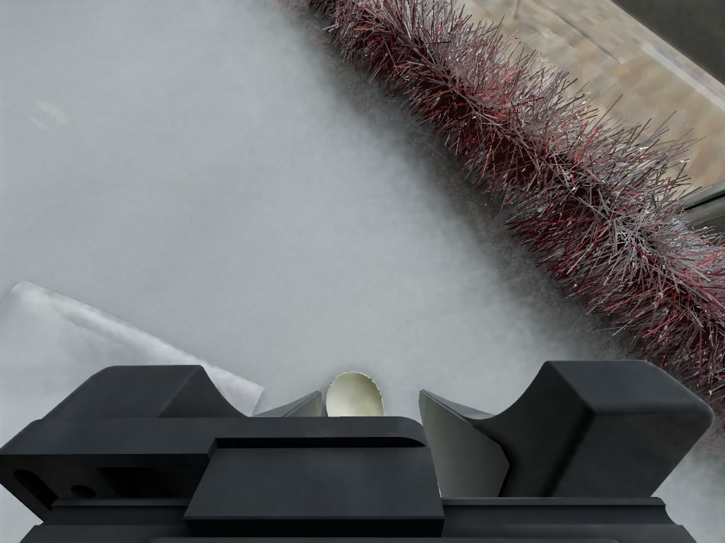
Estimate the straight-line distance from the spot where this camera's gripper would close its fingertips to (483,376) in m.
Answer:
0.083

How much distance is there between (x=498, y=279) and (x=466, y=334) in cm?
4.8

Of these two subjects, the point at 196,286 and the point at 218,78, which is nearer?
the point at 196,286

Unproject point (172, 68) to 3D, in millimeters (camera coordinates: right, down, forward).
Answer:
(-165, -176, 234)

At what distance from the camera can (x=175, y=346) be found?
18.0 cm

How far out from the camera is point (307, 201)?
0.209 m

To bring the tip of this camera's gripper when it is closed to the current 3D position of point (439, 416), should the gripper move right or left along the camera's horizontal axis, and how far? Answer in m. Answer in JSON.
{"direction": "right", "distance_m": 0.028}

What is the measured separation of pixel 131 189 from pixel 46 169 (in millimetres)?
68

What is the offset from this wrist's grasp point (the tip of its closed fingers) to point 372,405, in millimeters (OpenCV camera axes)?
(2, 15, 20)

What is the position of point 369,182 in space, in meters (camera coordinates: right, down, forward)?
(0.006, -0.071, 0.215)

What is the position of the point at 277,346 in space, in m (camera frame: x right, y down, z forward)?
(-0.058, 0.051, 0.182)

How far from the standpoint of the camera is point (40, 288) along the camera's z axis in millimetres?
183

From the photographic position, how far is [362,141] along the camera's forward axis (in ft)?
0.733

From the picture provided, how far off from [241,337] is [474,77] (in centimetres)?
23.5

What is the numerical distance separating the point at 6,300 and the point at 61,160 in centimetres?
11.0

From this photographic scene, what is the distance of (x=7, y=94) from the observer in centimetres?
22.1

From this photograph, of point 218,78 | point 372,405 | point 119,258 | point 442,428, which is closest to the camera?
point 442,428

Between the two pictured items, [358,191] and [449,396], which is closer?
[449,396]

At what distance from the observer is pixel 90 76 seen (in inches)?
9.01

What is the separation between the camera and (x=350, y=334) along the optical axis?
18.6cm

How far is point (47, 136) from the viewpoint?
214 millimetres

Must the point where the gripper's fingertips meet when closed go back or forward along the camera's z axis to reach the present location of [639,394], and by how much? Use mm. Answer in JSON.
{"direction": "back", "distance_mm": 110}

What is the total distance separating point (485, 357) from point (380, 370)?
0.073 meters

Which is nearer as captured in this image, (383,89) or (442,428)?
(442,428)

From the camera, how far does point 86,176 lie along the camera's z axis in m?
0.207

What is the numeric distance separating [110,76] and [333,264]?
0.254 m

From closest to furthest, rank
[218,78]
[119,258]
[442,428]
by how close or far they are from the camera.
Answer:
[442,428]
[119,258]
[218,78]
